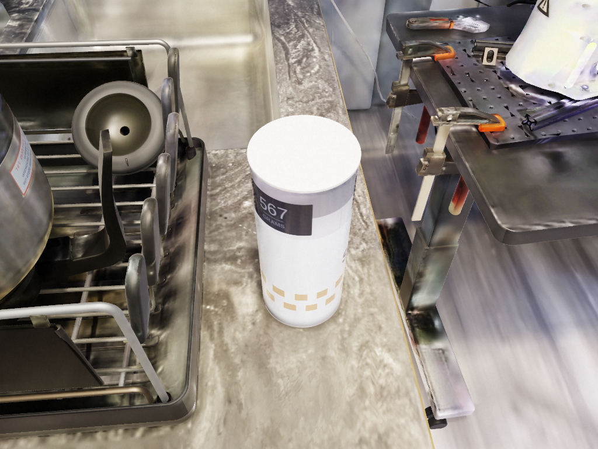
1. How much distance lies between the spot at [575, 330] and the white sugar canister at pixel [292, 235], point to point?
around 134.4 cm
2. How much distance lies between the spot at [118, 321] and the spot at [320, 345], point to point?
around 20.3 cm
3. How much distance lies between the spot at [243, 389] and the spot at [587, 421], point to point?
around 118.0 cm
